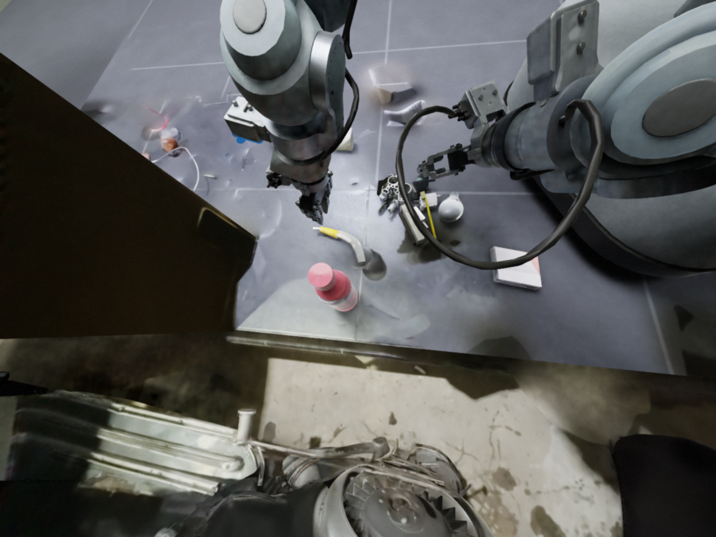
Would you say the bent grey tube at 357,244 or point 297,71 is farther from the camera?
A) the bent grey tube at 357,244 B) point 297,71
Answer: A
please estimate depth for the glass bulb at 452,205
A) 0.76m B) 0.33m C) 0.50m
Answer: C
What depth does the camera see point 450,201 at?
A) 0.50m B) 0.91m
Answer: A
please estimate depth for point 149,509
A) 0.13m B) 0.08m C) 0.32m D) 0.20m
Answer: C
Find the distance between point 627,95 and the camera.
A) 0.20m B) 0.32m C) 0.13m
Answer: C
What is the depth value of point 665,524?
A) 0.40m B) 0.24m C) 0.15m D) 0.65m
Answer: A
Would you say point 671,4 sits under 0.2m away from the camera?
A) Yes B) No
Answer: B
